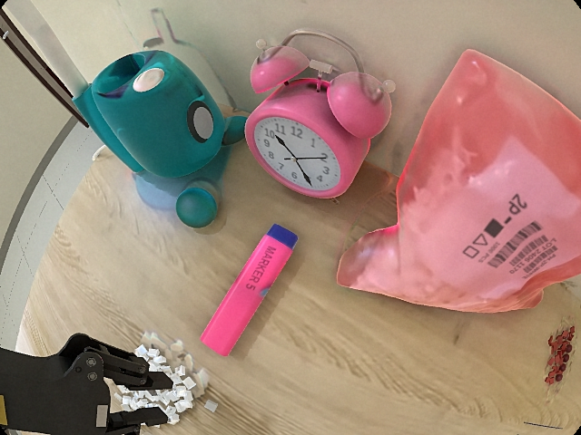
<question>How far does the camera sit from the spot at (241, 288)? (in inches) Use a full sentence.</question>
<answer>The camera depth at the spot at (241, 288) is 6.9 inches.</answer>
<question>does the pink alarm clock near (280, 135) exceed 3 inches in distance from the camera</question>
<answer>yep</answer>
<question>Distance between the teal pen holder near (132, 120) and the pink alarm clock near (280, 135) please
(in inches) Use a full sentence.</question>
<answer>From the teal pen holder near (132, 120) to the pink alarm clock near (280, 135) it is 4.6 inches.</answer>
